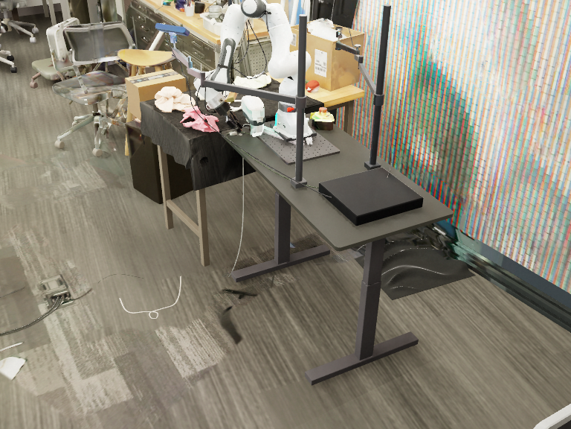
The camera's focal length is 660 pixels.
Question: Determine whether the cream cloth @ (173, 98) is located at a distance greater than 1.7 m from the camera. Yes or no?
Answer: Yes

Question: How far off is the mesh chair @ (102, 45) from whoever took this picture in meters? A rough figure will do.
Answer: 4.9 m

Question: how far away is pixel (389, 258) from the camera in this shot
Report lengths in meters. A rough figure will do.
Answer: 4.0 m

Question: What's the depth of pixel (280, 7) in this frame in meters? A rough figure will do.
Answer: 3.2 m

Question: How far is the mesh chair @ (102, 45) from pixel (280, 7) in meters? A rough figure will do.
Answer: 2.2 m

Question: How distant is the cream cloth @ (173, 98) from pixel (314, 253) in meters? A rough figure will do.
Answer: 1.2 m

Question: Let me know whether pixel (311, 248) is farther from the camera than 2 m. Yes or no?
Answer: Yes

